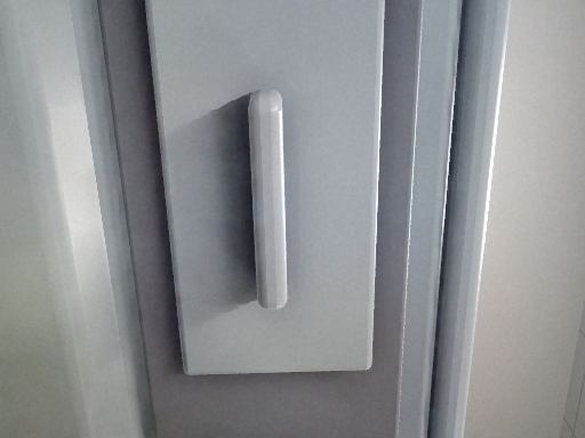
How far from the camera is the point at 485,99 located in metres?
0.144

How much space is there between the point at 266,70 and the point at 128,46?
0.100 ft

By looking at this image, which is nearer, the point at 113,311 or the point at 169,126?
the point at 169,126

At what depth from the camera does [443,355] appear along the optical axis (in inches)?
6.75

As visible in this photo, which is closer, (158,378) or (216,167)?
(216,167)

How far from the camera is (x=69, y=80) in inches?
5.39

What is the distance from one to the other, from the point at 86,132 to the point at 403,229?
0.256ft

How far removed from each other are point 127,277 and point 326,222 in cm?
5.3

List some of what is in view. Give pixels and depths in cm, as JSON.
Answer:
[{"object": "washing machine soap drawer", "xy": [273, 139], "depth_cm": 13.0}]

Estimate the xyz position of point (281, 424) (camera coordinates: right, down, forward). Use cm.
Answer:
(-0.3, 5.8, 17.8)

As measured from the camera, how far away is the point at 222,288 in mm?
156

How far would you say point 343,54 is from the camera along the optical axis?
0.440 ft

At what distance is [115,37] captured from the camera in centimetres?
13.6

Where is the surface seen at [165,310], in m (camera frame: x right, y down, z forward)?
(-0.033, 0.023, 0.163)

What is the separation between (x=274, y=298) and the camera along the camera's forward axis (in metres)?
0.144

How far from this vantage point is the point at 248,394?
0.174 m

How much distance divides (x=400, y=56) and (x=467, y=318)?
0.071 metres
